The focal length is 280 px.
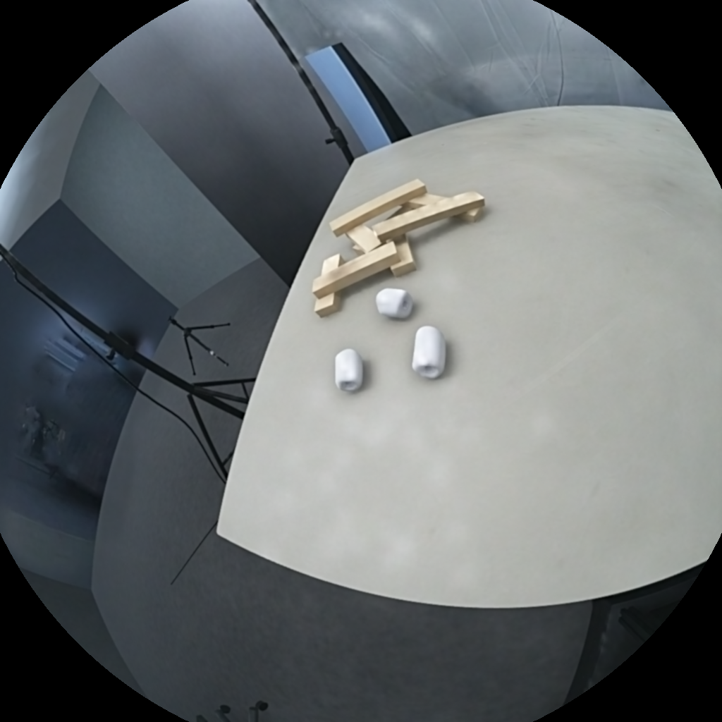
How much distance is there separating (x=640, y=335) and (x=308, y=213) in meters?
1.20

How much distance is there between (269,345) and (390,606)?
2.855 feet

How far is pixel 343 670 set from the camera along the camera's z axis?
0.50 meters

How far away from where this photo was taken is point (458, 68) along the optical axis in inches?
14.44

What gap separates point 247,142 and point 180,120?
1.127 ft

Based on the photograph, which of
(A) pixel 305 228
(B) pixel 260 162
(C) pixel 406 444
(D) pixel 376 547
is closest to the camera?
(D) pixel 376 547

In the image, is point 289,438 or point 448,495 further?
point 289,438

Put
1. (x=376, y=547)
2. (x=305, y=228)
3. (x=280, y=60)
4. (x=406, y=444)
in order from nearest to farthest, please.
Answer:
(x=376, y=547)
(x=406, y=444)
(x=280, y=60)
(x=305, y=228)

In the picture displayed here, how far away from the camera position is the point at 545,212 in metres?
0.17

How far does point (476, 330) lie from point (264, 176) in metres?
1.14

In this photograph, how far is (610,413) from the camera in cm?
8.7

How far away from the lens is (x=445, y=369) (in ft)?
0.47

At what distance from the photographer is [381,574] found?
0.330 ft

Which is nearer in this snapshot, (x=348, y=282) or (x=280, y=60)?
(x=348, y=282)

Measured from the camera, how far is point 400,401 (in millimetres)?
147

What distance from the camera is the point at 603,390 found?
0.306 feet

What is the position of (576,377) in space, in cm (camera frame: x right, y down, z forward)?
(10.3, 0.8, 10.4)

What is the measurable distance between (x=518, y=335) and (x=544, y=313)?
0.02 metres

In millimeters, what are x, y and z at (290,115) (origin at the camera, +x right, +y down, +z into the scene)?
(-251, -867, 679)

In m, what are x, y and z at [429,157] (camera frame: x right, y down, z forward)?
(0.103, -0.308, 0.329)

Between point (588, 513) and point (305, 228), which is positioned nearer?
point (588, 513)

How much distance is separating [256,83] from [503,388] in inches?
45.24

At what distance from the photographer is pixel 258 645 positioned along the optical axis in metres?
0.64
